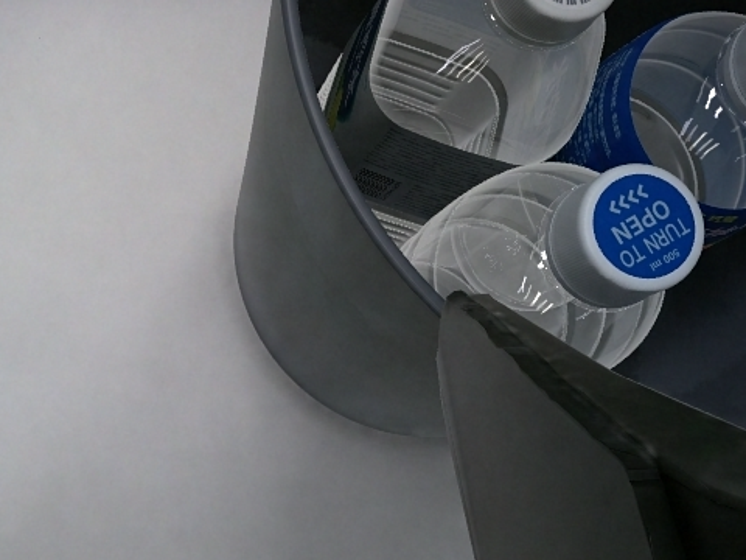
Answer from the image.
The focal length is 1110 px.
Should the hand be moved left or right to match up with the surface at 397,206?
right

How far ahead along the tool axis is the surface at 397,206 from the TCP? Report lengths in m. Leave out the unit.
0.157

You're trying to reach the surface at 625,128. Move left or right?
right

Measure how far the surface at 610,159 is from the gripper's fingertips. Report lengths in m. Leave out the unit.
0.214

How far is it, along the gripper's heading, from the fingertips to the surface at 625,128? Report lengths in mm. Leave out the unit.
124

